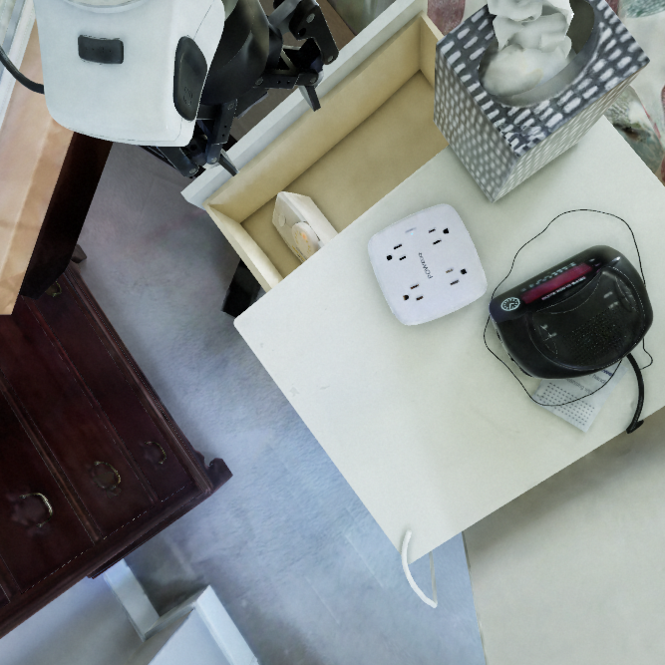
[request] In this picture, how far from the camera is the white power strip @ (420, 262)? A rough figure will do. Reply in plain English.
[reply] Roughly 42cm from the viewpoint.
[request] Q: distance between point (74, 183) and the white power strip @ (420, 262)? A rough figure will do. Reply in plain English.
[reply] ~41cm
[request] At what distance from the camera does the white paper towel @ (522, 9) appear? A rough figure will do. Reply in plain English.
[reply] It's about 30cm away.
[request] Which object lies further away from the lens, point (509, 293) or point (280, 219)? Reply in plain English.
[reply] Point (280, 219) is the more distant one.
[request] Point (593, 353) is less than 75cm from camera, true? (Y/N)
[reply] Y
